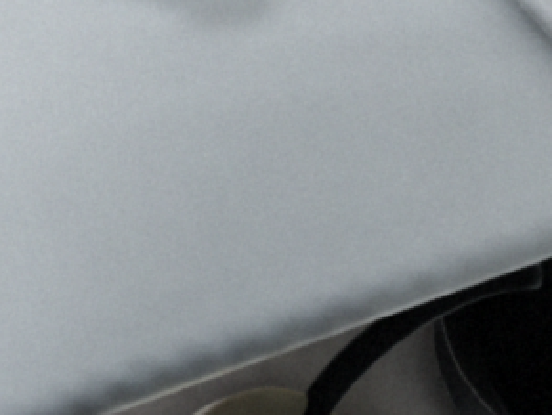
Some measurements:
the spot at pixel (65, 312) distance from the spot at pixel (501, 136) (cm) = 5.5
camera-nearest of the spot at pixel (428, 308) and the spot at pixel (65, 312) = spot at pixel (65, 312)
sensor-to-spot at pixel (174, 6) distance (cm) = 9.1
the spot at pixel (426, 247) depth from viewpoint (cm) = 8.8
